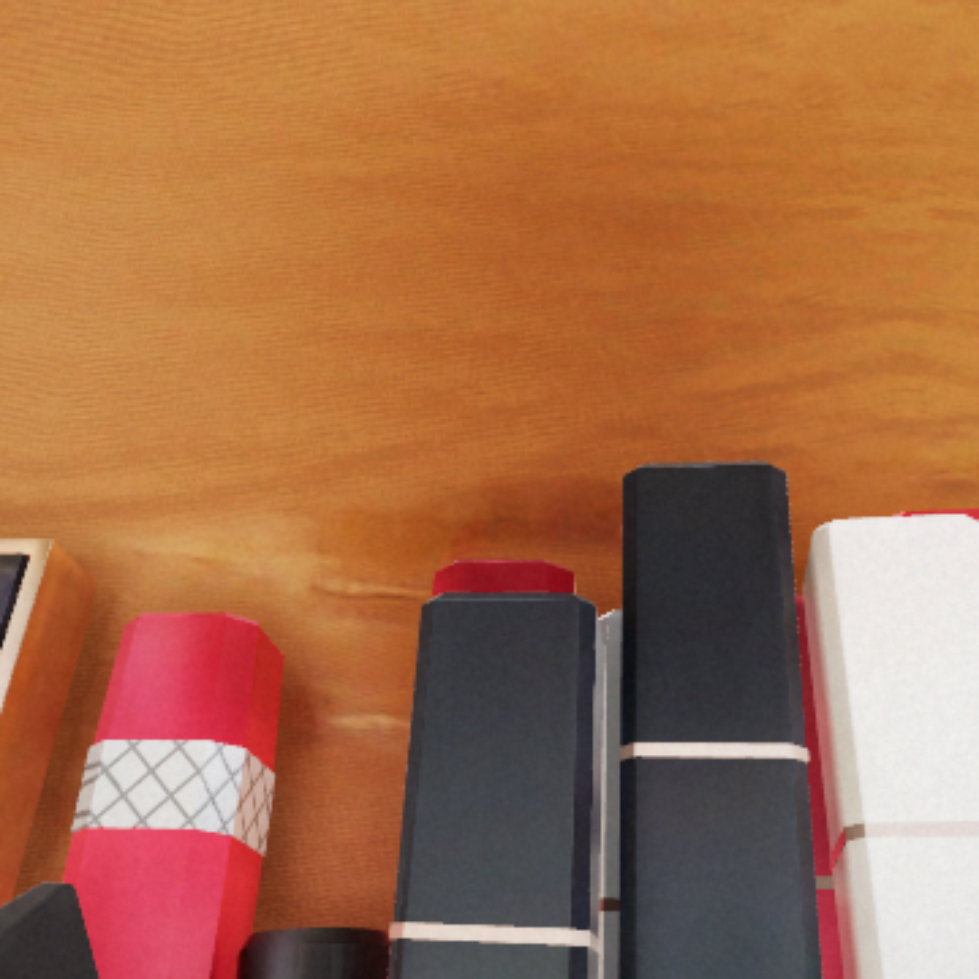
**Question:** How far is the white square lipstick at pixel 925,779 displaced sideways from the gripper fingers?
**Answer:** 3.3 centimetres right.

**Question:** Estimate how far the black square lipstick at pixel 738,798 sits to the left or right of the gripper tips.
**Answer:** 1.3 centimetres right.

**Question:** Is the gripper going to be short of the white square lipstick at pixel 925,779 even after moving 4.9 centimetres in the direction it points?
**Answer:** No.

**Question:** By how much, and which way, is the surface at 39,722 off to the side of the gripper?
**Answer:** 8.4 centimetres left.

**Question:** Relative move from jaws to the surface at 654,577?
**Answer:** 0.5 centimetres right, 1.6 centimetres up, 4.0 centimetres forward.

**Question:** Report the distance the black square lipstick at pixel 738,798 lies ahead of the fingertips along the gripper's heading.
**Answer:** 1.9 centimetres.

**Question:** With 3 centimetres more along my pointing direction, would I still be short of the surface at 39,722?
**Answer:** Yes.

**Question:** on the wrist cam picture how far up or down is the white square lipstick at pixel 925,779 from where the fingers aim
**Answer:** 0.3 centimetres up.

